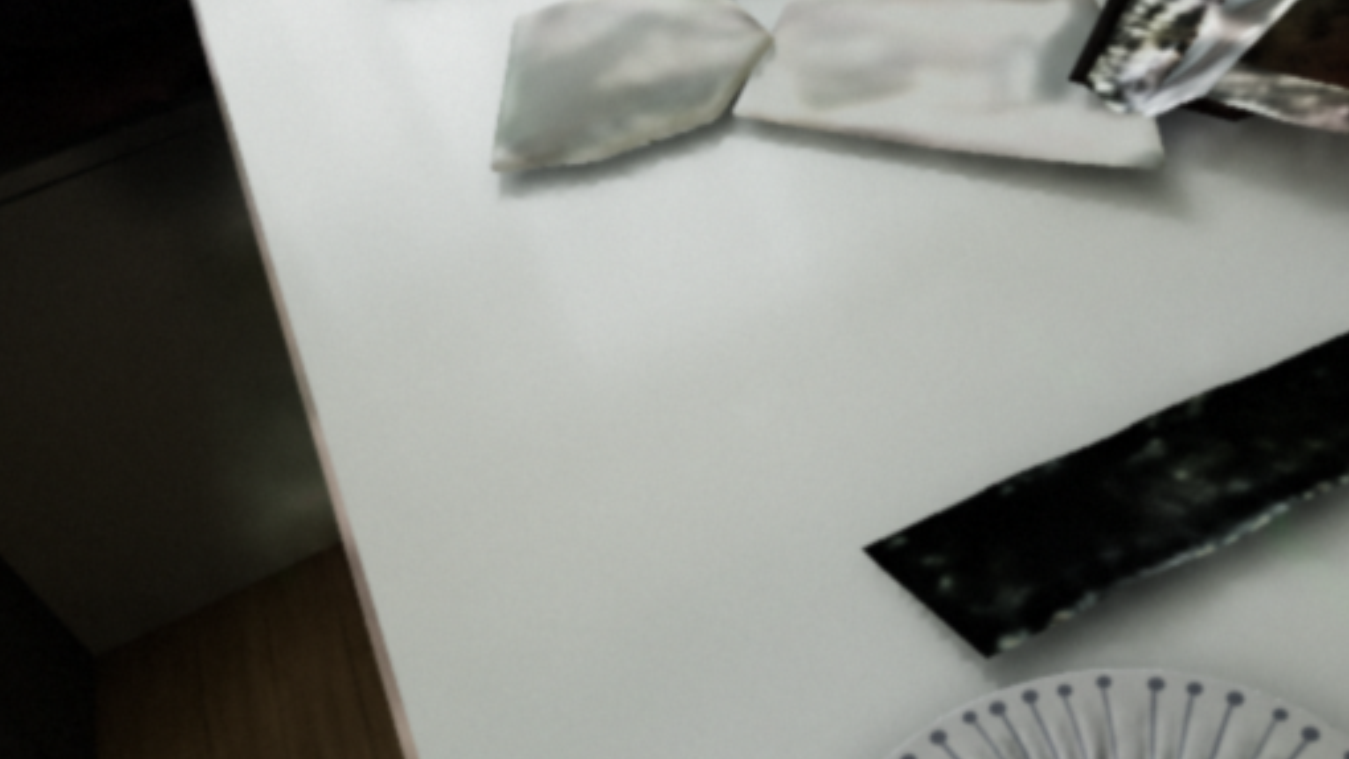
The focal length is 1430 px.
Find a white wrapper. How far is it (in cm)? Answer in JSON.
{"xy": [583, 107], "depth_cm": 41.2}
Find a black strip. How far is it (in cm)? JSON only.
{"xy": [1072, 532], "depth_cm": 26.8}
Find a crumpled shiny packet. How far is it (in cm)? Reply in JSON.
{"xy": [1241, 27], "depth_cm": 35.5}
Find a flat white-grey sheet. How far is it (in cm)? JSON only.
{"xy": [977, 67], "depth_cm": 39.2}
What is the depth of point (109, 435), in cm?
124.1
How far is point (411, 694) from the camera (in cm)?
27.7
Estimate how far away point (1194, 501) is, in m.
0.268
